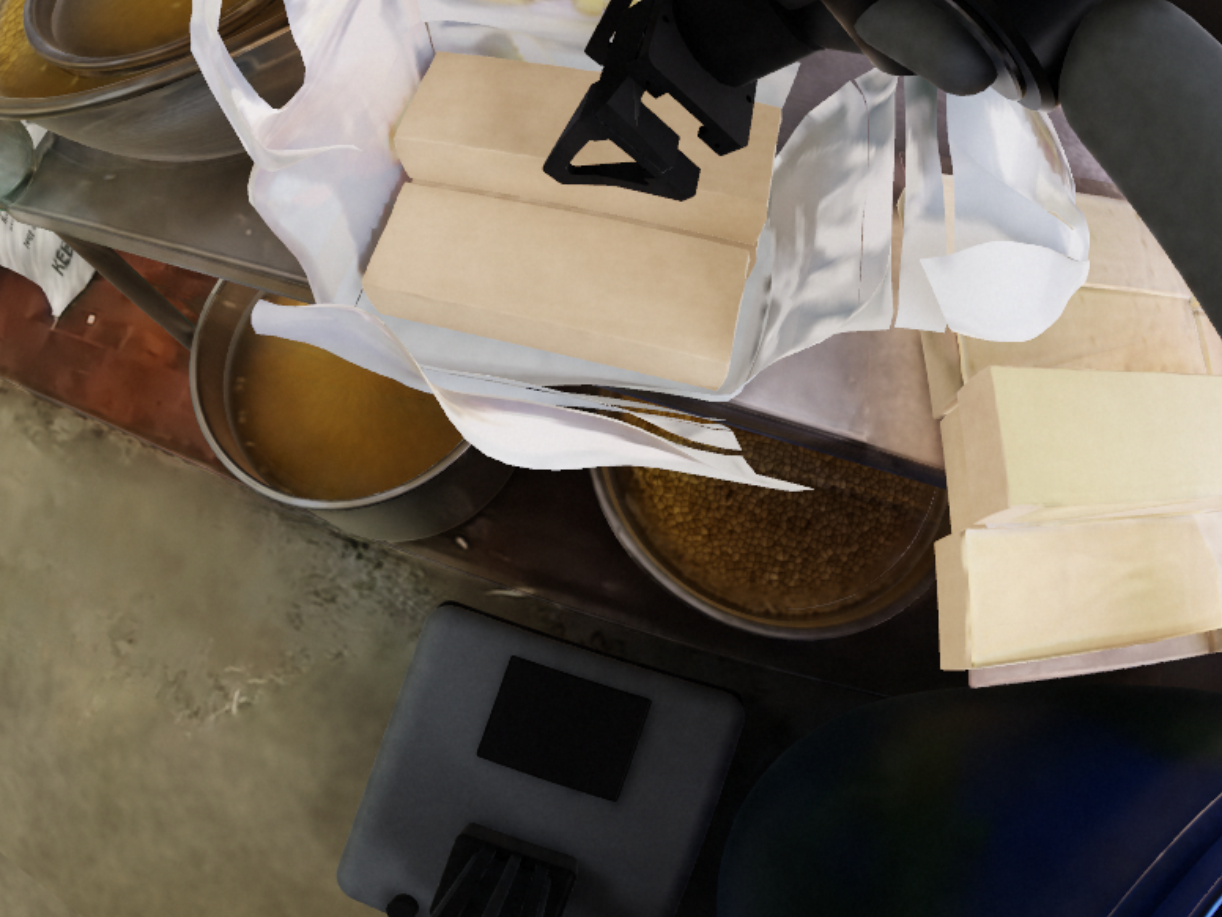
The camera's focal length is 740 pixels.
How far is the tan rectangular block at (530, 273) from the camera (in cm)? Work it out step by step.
Physical span: about 21.8 cm
Endpoints: (379, 239), (736, 321)
Span in pixels = sqrt((736 - 379)^2 + (321 - 239)^2) = 366 px
Distance from the camera = focal length * physical span / span in pixels = 740 * 21.8 / 366 = 44.1 cm
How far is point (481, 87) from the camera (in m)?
0.421
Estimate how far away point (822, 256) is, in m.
0.370
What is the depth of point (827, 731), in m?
0.839
